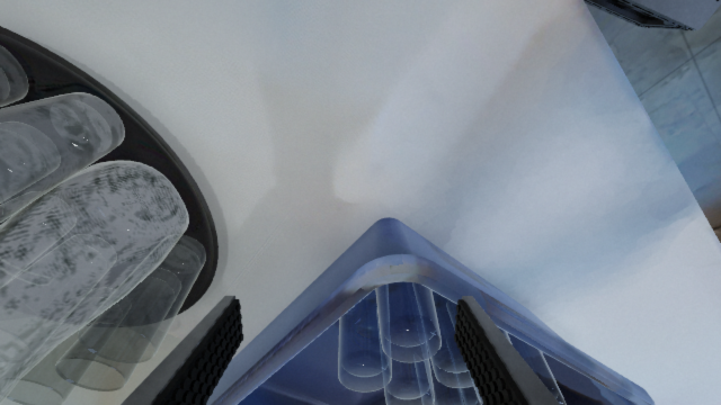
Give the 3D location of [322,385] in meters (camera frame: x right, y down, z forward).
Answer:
(-0.069, 0.335, 0.544)

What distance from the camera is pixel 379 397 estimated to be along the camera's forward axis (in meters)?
0.570

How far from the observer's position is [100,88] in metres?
0.243

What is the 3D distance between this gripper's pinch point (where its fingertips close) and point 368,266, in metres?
0.061

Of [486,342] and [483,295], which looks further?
[483,295]

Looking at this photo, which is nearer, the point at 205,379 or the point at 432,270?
the point at 205,379

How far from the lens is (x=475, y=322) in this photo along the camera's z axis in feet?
0.367

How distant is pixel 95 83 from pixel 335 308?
0.867 ft

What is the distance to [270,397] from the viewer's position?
1.745 feet

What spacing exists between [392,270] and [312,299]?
0.162 metres

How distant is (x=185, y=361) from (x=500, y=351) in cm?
10.0

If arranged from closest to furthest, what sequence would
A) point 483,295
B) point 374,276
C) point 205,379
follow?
point 205,379 → point 374,276 → point 483,295

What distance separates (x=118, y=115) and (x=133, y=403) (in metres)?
0.286

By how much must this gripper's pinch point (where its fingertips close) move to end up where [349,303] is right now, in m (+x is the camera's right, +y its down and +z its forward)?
(-0.002, 0.024, 0.064)

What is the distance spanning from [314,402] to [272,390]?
0.299ft

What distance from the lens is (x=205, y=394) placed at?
10.1cm

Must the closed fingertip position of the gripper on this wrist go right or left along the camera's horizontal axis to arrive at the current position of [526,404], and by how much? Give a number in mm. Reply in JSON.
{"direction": "right", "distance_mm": 49}

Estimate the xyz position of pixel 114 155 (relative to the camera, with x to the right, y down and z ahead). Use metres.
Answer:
(-0.243, -0.046, 0.294)

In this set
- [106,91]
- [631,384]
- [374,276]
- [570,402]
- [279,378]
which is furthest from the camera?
[279,378]

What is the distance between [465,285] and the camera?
21.5cm

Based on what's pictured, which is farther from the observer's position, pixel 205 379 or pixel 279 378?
pixel 279 378

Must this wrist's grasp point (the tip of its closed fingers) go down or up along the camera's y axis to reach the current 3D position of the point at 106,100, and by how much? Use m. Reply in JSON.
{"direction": "up", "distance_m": 0.138}

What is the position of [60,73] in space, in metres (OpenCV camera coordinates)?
(-0.255, -0.110, 0.253)

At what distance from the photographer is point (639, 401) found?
29.1cm

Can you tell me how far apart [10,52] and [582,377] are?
661 millimetres

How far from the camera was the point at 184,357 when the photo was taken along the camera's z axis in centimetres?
9.3

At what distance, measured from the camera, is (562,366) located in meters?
0.380
